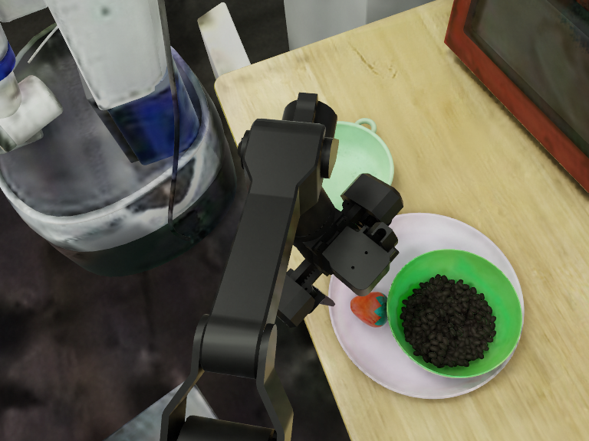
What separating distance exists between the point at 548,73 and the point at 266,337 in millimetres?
560

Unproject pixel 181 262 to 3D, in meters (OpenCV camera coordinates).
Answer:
(-0.332, 0.125, 1.725)

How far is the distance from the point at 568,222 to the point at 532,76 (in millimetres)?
204

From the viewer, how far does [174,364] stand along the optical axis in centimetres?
160.0

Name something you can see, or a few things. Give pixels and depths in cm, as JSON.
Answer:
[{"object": "green bowl", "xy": [475, 266], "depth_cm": 73.6}]

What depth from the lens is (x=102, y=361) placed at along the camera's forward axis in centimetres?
162.0

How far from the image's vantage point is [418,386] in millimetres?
722

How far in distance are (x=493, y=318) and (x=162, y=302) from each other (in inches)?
44.90

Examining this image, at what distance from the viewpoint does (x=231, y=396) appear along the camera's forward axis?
1.55 metres

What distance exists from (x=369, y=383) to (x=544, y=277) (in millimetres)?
271

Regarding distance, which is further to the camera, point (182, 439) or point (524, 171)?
point (524, 171)

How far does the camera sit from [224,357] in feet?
1.23

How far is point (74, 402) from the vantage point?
157.9cm

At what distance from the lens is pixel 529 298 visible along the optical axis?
76.3 centimetres

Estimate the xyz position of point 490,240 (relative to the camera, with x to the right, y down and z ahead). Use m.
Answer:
(0.259, 0.027, 0.777)

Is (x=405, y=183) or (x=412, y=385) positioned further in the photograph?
(x=405, y=183)

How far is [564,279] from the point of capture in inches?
30.31

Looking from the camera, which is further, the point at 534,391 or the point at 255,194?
the point at 534,391
